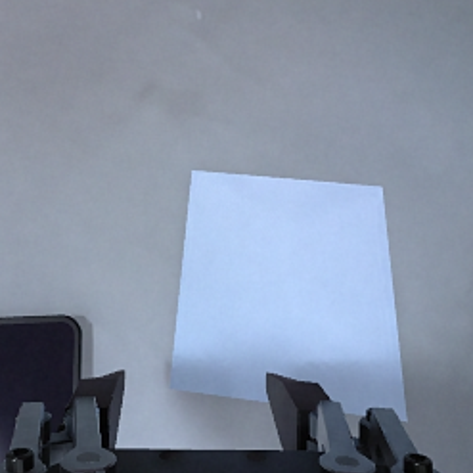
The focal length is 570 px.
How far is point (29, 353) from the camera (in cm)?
24.4
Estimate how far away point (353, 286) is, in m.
0.27
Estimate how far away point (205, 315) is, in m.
0.26
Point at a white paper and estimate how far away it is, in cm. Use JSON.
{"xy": [269, 301], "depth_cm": 26.2}
